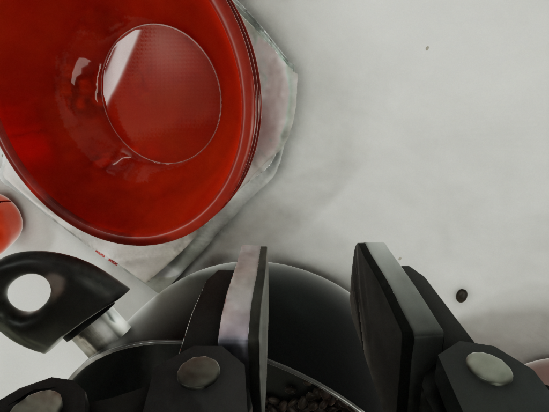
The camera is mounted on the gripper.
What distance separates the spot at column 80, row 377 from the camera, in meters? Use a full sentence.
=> Seen from the camera, the spot at column 80, row 377 lies at a depth of 0.224 metres.
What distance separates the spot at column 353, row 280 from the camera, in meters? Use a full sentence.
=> Seen from the camera, the spot at column 353, row 280 lies at a depth of 0.087 metres.
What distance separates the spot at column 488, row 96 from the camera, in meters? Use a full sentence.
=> Seen from the camera, the spot at column 488, row 96 lies at a depth of 0.198 metres.
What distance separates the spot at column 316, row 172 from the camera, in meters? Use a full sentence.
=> Seen from the camera, the spot at column 316, row 172 lies at a depth of 0.236 metres.
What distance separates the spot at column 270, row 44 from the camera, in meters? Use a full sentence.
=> Seen from the camera, the spot at column 270, row 44 lies at a depth of 0.199 metres.
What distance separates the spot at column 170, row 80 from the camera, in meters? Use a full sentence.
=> Seen from the camera, the spot at column 170, row 80 lies at a depth of 0.223 metres.
